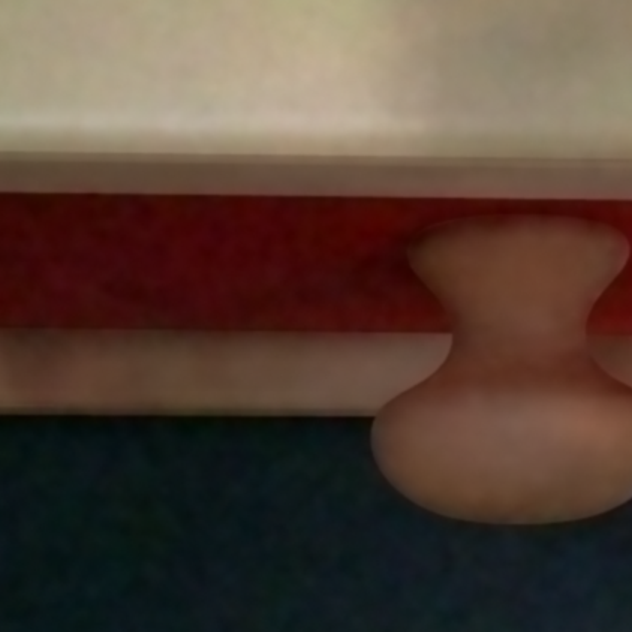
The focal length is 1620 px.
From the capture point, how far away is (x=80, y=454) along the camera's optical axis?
0.188 metres

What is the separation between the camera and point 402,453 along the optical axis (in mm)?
124

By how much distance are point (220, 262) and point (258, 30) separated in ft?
0.212

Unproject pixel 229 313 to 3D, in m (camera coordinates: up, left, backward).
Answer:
(0.000, 0.009, -0.169)

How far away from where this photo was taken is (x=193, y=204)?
0.125 metres

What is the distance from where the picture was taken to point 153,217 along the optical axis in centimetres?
12.9

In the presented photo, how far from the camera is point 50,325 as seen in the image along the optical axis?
0.178m

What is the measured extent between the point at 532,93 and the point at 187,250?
6.4 cm

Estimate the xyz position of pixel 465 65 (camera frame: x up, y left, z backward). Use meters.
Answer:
(0.012, -0.007, -0.080)

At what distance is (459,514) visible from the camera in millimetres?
127

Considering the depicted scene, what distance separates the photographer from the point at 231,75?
0.265ft

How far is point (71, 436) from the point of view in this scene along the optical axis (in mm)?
188

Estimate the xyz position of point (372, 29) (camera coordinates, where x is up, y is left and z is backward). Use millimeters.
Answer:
(14, -3, -81)

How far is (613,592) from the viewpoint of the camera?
18.3 centimetres
